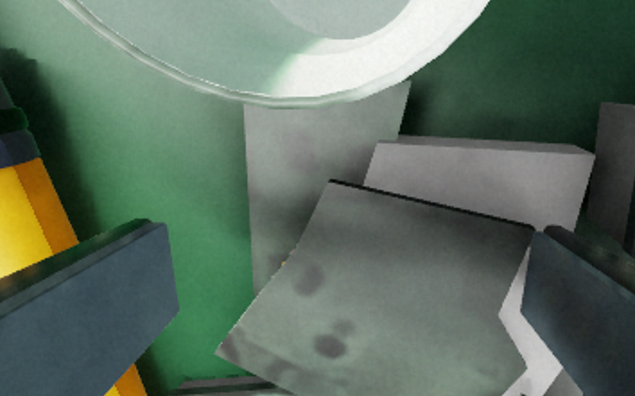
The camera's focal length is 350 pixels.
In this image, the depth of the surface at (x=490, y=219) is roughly 77 mm.
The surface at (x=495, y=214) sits 79 mm from the camera.
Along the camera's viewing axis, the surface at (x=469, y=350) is 90 mm out.
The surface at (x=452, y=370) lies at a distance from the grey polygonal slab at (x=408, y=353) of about 14 mm.
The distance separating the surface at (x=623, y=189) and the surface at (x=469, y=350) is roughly 56 mm.
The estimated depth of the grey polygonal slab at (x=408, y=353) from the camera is 96 mm.
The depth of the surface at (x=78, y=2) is 47 mm.
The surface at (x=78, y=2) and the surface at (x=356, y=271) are 71 mm apart.
